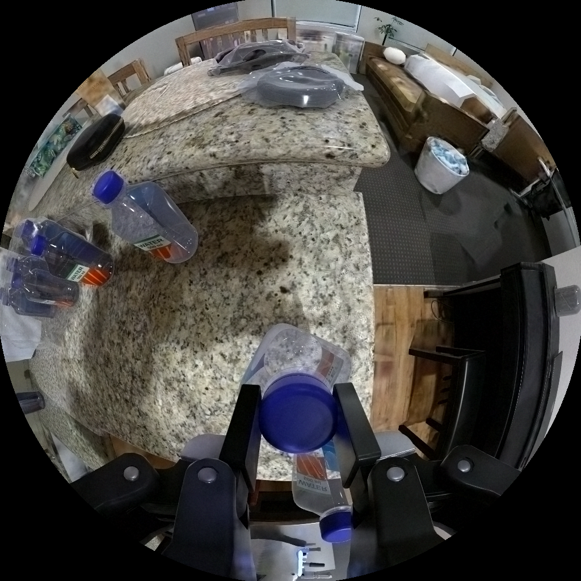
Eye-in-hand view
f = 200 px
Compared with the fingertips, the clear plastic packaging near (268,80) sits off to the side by 35 mm to the left.
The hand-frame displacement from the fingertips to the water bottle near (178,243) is 146 mm to the left, 78 mm up and 169 mm forward.
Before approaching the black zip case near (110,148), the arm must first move 315 mm to the left and 268 mm up.
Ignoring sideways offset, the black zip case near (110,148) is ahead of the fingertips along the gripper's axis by 161 mm.
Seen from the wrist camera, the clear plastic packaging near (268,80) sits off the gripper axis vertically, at 322 mm up.
